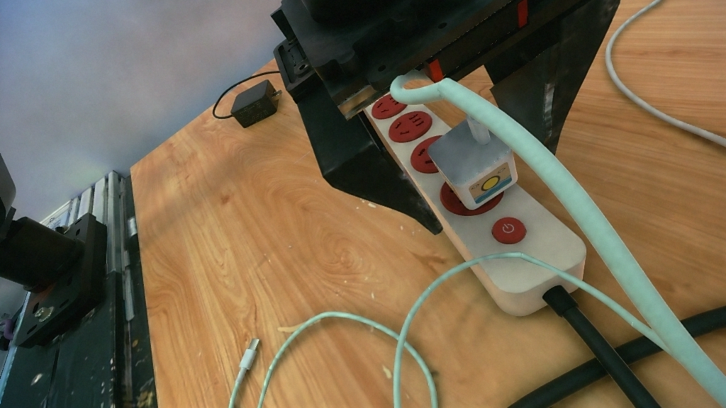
Operator: Note to self: check how much farther the large black power adapter plug at pixel <247, 112> is from the camera than the power strip cable at pixel <594, 370>. [cm]
Robot: 32.3 cm
Operator: Note to self: check how much farther the surface at <202, 161> is from the camera than the round charger cable at pixel <615, 78>. [cm]
Robot: 22.9 cm
Operator: Note to self: check how much farther the surface at <74, 278> is from the camera than the surface at <400, 66>. [cm]
Robot: 24.5 cm
Operator: Note to self: check how much farther the surface at <85, 223> is from the camera than the surface at <417, 401>. [cm]
Robot: 26.2 cm
